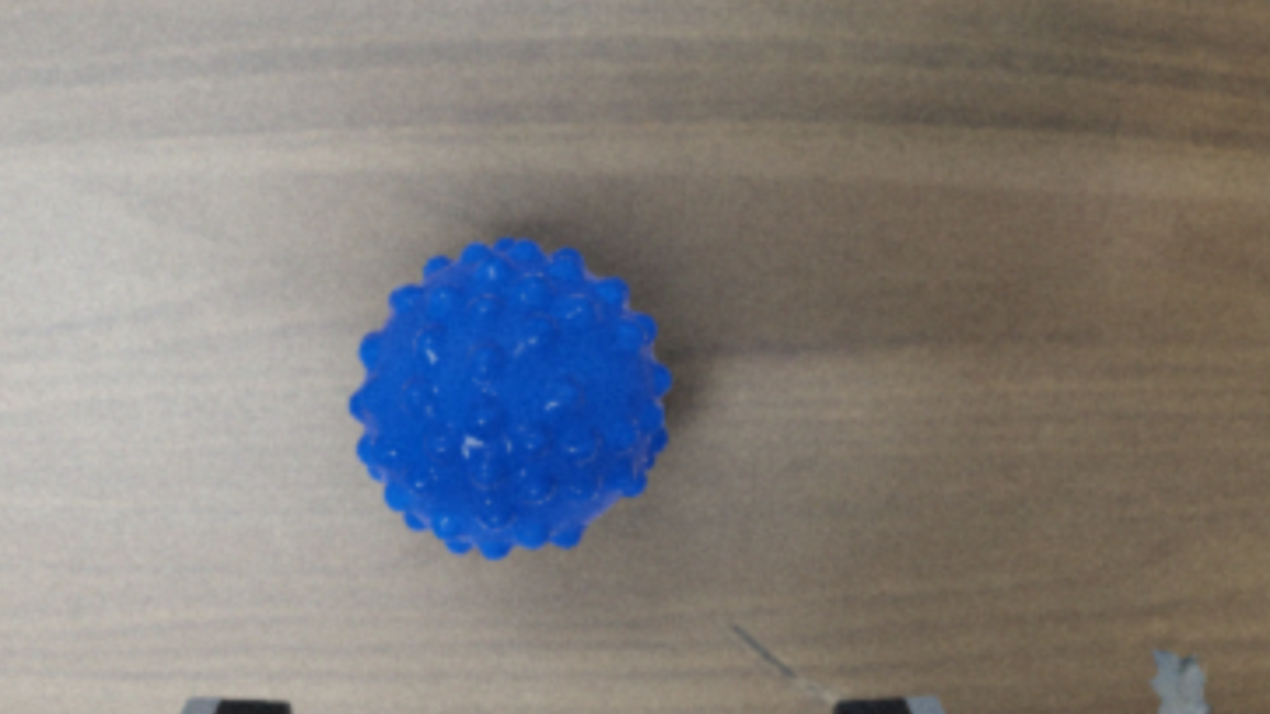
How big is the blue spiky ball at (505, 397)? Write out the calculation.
Physical size ≈ 5.9 cm
Opposite edges: (360, 420), (671, 371)
Size in the image = √((671 - 360)² + (420 - 371)²) = 315 px
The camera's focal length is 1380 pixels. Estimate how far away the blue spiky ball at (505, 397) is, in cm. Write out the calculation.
Distance = focal length × physical size / size in the image = 1380 × 5.9 / 315 = 25.8 cm
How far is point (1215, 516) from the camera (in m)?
0.31
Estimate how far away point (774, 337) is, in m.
0.29
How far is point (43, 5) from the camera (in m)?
0.27
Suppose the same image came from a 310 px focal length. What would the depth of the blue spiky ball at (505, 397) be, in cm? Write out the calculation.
Distance = focal length × physical size / size in the image = 310 × 5.9 / 315 = 5.8 cm
